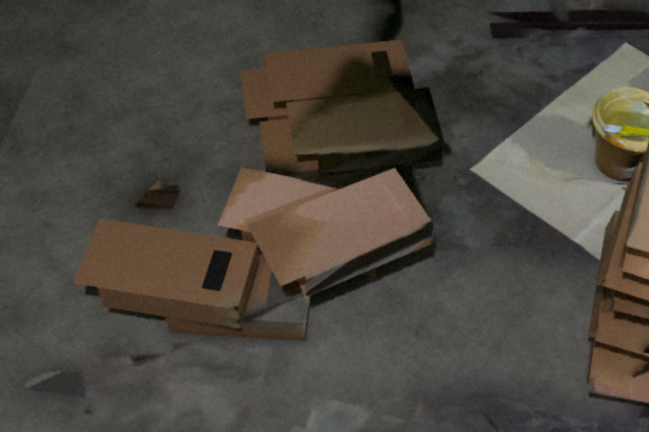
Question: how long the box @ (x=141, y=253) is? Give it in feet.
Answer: It's about 0.9 feet long.

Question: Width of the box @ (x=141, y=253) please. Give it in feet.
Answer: Close to 0.5 feet.

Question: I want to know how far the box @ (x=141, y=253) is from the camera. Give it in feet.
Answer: About 5.5 feet.

